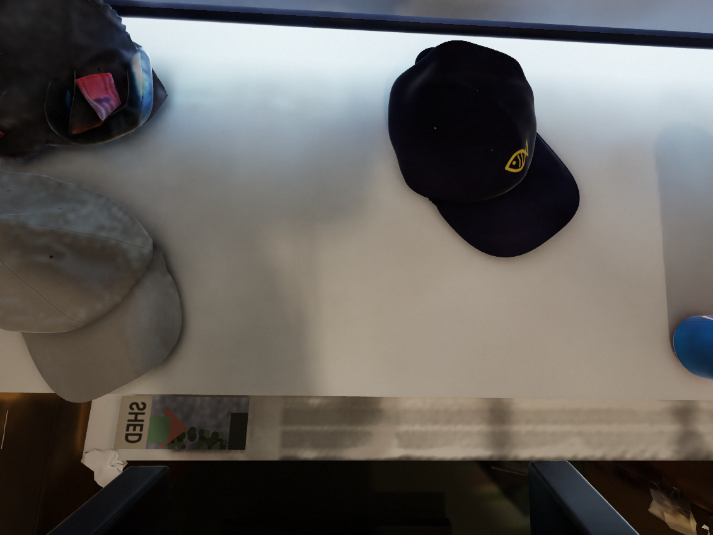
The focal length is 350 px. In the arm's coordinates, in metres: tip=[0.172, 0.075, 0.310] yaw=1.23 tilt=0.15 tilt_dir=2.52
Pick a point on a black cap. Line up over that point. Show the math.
Black cap: at (527, 188)
Where the gripper would land: (356, 350)
Offset right in the image ≈ 0.198 m
Offset up in the image ≈ 0.181 m
Image right, in the arm's axes = (cos(yaw), sin(yaw)) = (cos(1.23), sin(1.23)) = (0.334, 0.942)
Image up, in the arm's axes = (-sin(yaw), cos(yaw)) = (-0.942, 0.334)
Move = offset right * image right + offset up * image up = 0.198 * (0.334, 0.942) + 0.181 * (-0.942, 0.334) = (-0.104, 0.247) m
Goal = tip + move = (0.172, 0.075) + (-0.104, 0.247) = (0.068, 0.322) m
Length of the move = sqrt((-0.104)^2 + 0.247^2) = 0.268 m
Lined up before moving (within 0.02 m)? 0.268 >= 0.02, so no
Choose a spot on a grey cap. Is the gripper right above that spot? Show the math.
Grey cap: at (97, 269)
Where the gripper would land: (356, 350)
Offset right in the image ≈ -0.245 m
Offset up in the image ≈ 0.081 m
Image right, in the arm's axes = (cos(yaw), sin(yaw)) = (cos(1.23), sin(1.23)) = (0.334, 0.942)
Image up, in the arm's axes = (-sin(yaw), cos(yaw)) = (-0.942, 0.334)
Move = offset right * image right + offset up * image up = -0.245 * (0.334, 0.942) + 0.081 * (-0.942, 0.334) = (-0.158, -0.204) m
Goal = tip + move = (0.172, 0.075) + (-0.158, -0.204) = (0.014, -0.129) m
Length of the move = sqrt((-0.158)^2 + (-0.204)^2) = 0.258 m
Lined up (within 0.02 m)? 0.258 >= 0.02, so no
